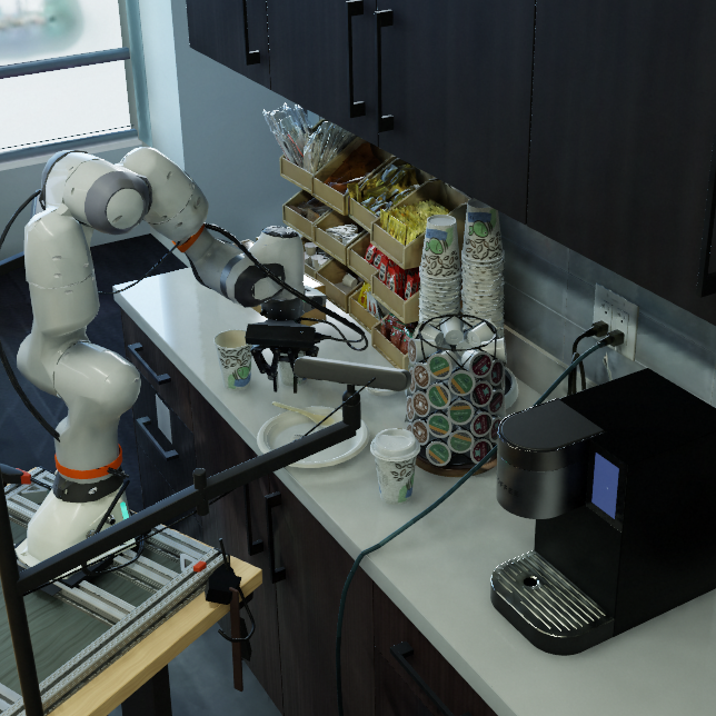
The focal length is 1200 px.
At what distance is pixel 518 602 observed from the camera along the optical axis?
195.8cm

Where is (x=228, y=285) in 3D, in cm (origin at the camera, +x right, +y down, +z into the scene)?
(-24.2, -13.7, 224.8)

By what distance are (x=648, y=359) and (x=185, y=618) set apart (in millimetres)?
971

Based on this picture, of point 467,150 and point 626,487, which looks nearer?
point 626,487

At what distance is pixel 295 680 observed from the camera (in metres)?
2.69

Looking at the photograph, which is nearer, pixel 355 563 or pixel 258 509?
pixel 355 563

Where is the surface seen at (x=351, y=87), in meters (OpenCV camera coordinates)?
(-0.011, -0.500, 2.200)

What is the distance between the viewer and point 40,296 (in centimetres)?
197.6

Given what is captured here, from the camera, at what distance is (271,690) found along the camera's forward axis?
2.85 meters

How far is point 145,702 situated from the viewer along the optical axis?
2510mm

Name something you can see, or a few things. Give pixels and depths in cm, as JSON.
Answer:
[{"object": "black coffee machine", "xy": [579, 455], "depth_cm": 184.8}]

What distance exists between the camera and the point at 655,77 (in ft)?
5.07

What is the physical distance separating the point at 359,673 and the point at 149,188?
101.5 cm

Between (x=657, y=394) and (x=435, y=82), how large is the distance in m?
0.63

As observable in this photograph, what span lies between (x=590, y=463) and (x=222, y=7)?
142.5 centimetres

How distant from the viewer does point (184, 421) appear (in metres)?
2.93

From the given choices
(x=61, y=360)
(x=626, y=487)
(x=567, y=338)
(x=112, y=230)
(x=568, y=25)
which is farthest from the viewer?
(x=567, y=338)

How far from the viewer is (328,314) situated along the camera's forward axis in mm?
2183
